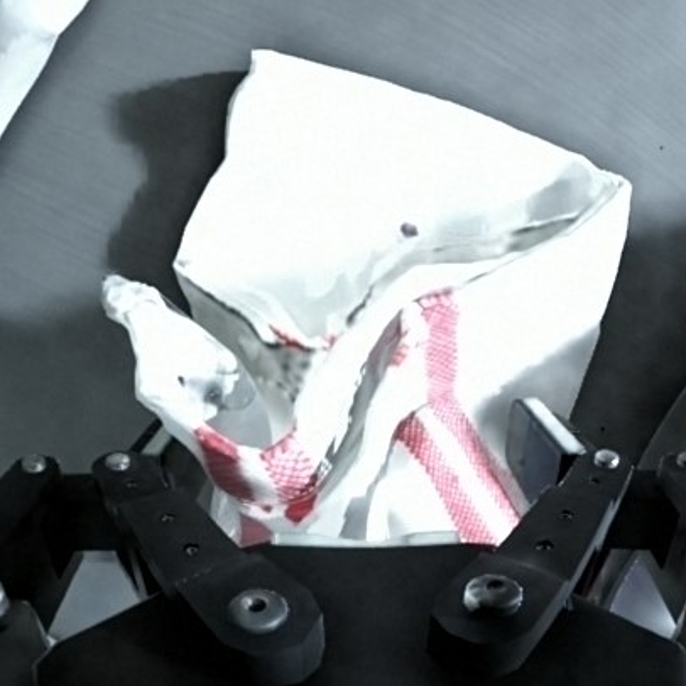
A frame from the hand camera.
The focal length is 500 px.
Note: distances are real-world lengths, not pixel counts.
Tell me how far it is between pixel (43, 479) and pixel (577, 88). 0.175 meters
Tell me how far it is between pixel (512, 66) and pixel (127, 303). 0.127 meters
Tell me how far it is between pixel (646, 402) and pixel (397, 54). 0.174 meters
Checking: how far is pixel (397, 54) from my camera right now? 0.126 meters
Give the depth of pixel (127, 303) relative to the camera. 0.113 meters
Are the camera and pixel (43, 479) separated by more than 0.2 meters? no
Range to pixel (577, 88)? 0.129 meters
